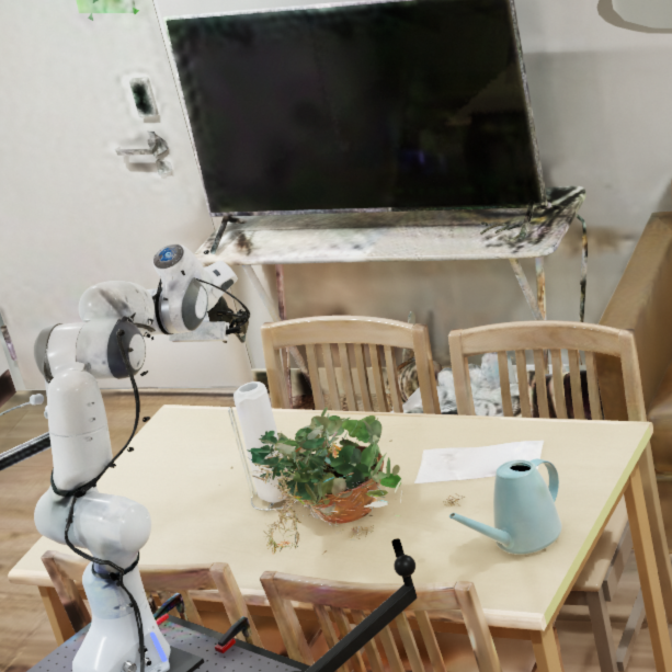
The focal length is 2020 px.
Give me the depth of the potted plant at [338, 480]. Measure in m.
4.41
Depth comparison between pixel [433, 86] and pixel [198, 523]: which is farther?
pixel [433, 86]
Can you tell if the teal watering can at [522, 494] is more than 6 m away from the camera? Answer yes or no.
no
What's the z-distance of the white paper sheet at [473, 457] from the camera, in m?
4.61
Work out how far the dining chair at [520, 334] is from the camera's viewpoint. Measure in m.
4.91
